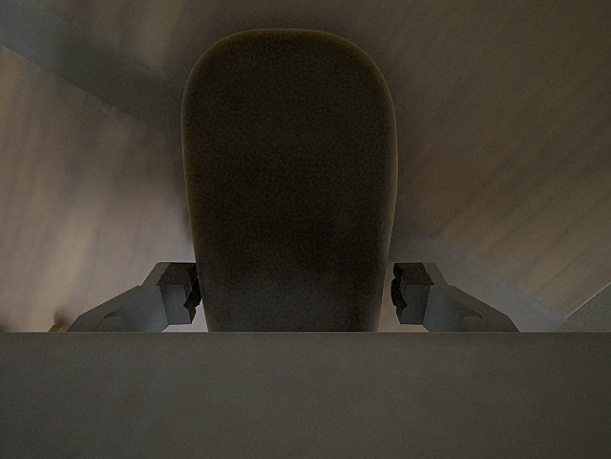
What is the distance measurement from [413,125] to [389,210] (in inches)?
1.62

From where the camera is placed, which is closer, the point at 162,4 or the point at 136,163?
the point at 162,4

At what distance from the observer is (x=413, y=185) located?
0.458 ft

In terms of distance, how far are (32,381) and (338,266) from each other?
0.078 m

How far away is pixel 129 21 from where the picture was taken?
4.42 inches

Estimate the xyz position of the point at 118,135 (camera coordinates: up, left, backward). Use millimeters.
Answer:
(35, 69, -129)

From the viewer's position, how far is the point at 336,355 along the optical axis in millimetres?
79

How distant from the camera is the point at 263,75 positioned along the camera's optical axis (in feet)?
0.300

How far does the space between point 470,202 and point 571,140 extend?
0.041 metres

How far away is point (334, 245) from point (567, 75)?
10.2 cm

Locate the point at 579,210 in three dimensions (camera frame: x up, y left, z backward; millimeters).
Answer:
(8, -115, -146)

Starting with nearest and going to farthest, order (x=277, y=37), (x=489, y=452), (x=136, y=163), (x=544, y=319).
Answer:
(x=489, y=452) < (x=277, y=37) < (x=136, y=163) < (x=544, y=319)

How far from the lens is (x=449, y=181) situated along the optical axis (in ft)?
0.456

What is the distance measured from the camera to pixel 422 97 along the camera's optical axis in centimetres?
12.4

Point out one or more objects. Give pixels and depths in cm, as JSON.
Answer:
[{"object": "dark elongated rounded case", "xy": [278, 147], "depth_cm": 9.6}]

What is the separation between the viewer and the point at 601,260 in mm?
157

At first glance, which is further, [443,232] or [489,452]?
[443,232]

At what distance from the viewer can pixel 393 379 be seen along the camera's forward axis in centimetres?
7.4
